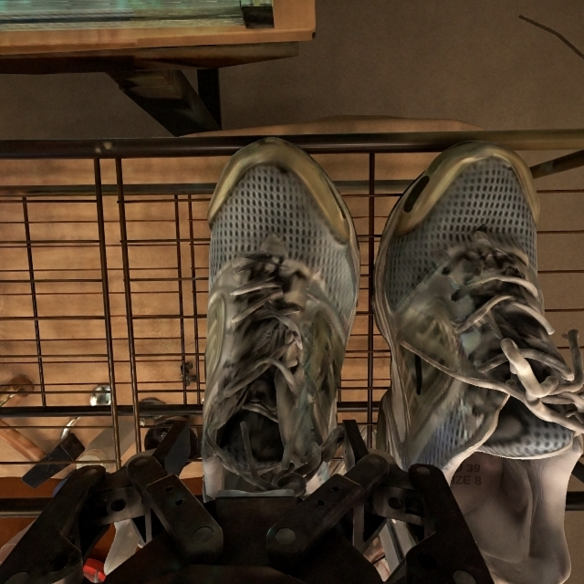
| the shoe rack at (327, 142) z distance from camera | 244 millimeters |
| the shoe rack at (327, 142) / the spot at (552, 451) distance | 222 millimeters |
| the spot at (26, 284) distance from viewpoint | 578 millimeters |
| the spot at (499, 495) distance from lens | 236 millimeters |
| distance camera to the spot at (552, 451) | 158 millimeters |
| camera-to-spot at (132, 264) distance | 573 millimeters |
